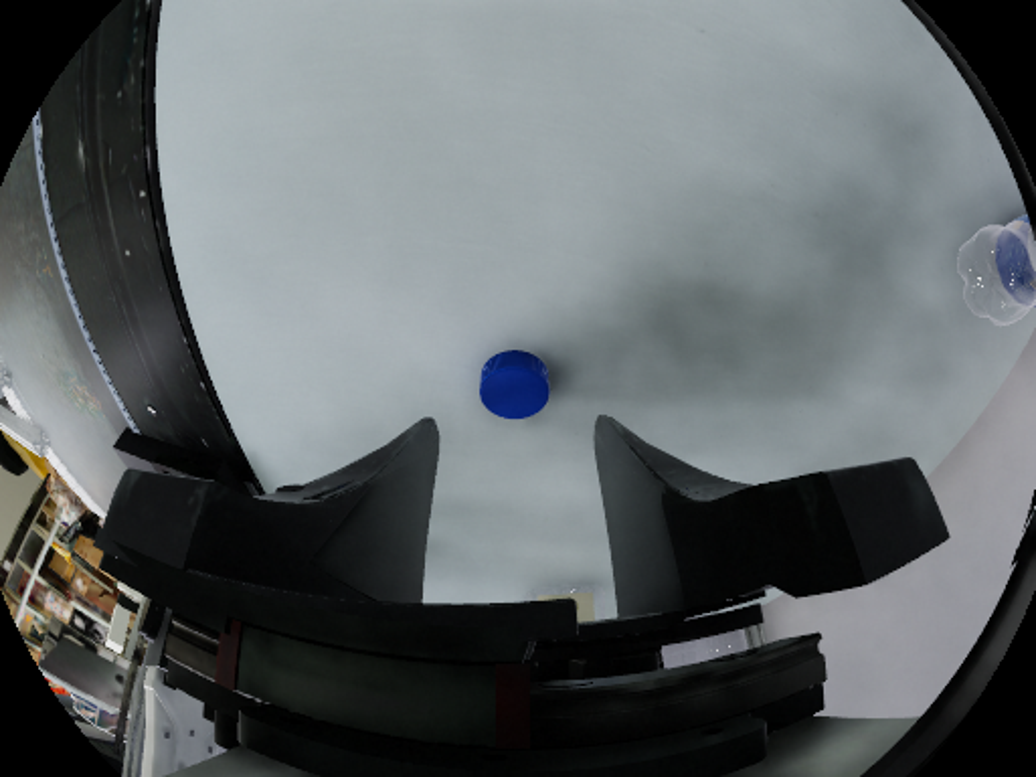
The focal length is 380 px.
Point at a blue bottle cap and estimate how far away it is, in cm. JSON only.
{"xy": [508, 371], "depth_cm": 15.4}
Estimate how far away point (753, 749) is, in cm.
1.7
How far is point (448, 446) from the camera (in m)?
0.203
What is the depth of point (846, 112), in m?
0.082
